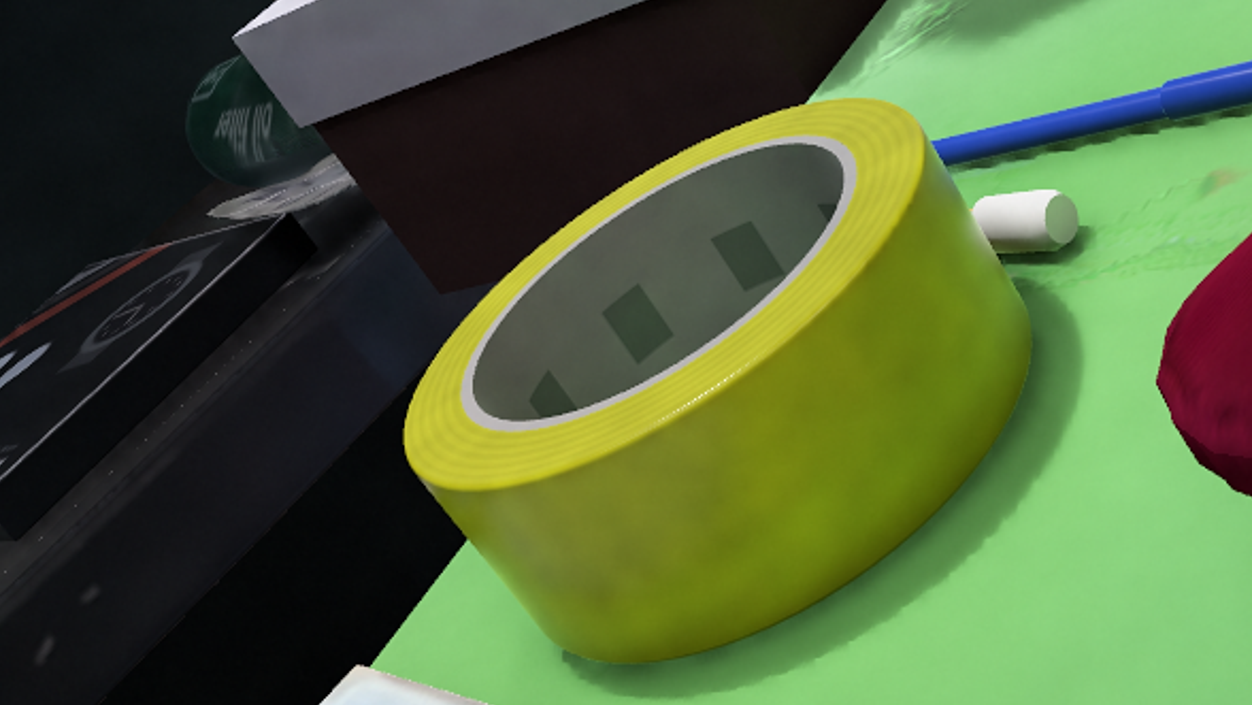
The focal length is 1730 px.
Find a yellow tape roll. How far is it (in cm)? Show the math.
Location: (610, 465)
Endpoints: (481, 554), (977, 223)
Span in pixels = √((977 − 481)² + (554 − 223)²) = 596 px
Physical span ≈ 10.1 cm
Depth = focal length × physical span / span in pixels = 1730 × 10.1 / 596 = 29.3 cm
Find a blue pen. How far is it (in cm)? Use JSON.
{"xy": [1221, 88], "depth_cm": 33.8}
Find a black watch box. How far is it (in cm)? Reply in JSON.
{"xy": [141, 343], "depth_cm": 82.2}
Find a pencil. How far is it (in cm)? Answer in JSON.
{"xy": [1008, 218], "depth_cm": 33.3}
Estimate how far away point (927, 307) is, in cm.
28.1
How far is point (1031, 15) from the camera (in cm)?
44.1
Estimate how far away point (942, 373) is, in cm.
28.2
